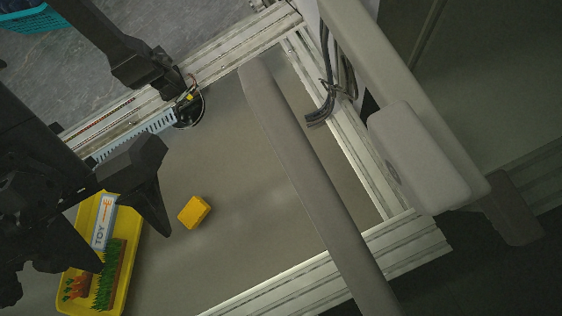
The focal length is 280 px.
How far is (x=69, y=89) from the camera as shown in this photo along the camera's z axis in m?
0.709

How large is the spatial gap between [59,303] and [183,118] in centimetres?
46.6

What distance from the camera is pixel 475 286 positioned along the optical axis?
1080 millimetres

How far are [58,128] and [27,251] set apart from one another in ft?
0.373

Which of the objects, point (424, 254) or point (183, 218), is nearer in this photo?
point (424, 254)

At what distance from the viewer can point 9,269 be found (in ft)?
1.167

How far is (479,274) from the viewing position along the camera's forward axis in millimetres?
1084

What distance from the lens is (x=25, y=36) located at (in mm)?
778

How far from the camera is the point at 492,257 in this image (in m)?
1.083

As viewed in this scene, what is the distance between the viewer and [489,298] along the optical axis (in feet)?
3.488

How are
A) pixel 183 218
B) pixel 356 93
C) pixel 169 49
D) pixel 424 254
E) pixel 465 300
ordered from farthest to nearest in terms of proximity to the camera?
pixel 465 300 → pixel 169 49 → pixel 183 218 → pixel 424 254 → pixel 356 93

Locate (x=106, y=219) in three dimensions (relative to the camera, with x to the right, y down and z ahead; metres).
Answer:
(-0.373, 0.131, 0.596)

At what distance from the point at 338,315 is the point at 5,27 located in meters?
1.459

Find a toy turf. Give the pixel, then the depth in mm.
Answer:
(104, 288), 558 mm

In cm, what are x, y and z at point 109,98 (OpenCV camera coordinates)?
(-41.6, -14.4, 67.5)

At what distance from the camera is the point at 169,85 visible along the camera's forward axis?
23.10 inches

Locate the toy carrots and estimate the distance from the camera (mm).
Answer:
(82, 290), 584 mm

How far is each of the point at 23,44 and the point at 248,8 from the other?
0.660 metres

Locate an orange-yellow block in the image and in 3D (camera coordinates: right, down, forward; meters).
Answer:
(185,216), at (-0.189, 0.116, 0.552)

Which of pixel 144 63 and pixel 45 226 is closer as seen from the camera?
pixel 45 226
